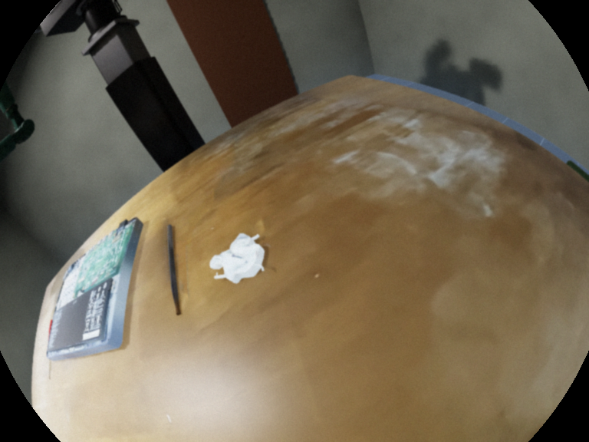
Input: What's the distance between the spot at (95, 352) and the open laptop @ (117, 265)? Report lengths in centimetres. Return JSON.
Output: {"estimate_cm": 12.8}
Input: In terms of distance to the camera, which is greater: the white crumpled cloth @ (248, 265) or the long thin dark rod @ (170, 235)? Return JSON.
Output: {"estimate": "long thin dark rod"}
Input: Which of the spot at (149, 119) and the open laptop @ (117, 265) is at the greater distance from the camera? Return JSON.
Output: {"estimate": "spot at (149, 119)"}
Input: For the spot at (121, 44) and the spot at (95, 352), which is farther from the camera? Return JSON.
Output: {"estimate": "spot at (121, 44)"}
